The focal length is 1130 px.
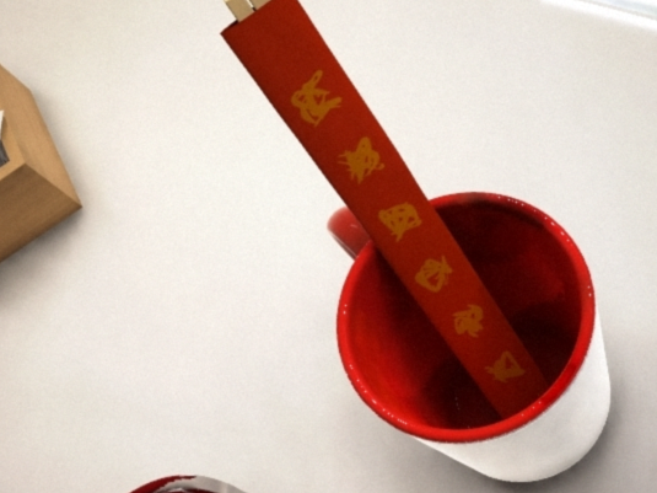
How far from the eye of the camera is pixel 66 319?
1.899 feet

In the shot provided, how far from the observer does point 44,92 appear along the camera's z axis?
2.102 feet

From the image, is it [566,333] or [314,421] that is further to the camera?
[314,421]

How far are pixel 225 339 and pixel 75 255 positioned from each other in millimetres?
104

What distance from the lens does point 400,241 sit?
40.3cm

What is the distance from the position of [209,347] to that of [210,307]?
0.066 ft

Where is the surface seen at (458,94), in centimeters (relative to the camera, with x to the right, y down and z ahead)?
(6.3, -7.4, 55.0)

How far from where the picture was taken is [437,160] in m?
0.540

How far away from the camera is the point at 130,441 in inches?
21.27

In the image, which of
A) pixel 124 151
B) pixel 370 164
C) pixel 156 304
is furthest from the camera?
pixel 124 151

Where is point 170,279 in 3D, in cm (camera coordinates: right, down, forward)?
(-7.9, 1.7, 56.6)

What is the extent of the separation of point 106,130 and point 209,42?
0.074 meters

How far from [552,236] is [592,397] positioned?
0.065 metres

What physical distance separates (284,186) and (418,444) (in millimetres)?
149

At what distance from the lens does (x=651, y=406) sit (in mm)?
465

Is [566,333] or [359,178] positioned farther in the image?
[566,333]

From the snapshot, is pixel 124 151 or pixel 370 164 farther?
pixel 124 151

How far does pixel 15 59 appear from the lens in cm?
65.8

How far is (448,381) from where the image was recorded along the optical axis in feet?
1.600

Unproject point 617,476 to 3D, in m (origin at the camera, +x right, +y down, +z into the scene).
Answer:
(0.117, 0.093, 0.460)

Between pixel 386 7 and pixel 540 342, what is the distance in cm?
20.0

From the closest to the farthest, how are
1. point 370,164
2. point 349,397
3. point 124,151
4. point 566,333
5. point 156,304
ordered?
point 370,164, point 566,333, point 349,397, point 156,304, point 124,151

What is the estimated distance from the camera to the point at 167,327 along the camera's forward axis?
557 millimetres
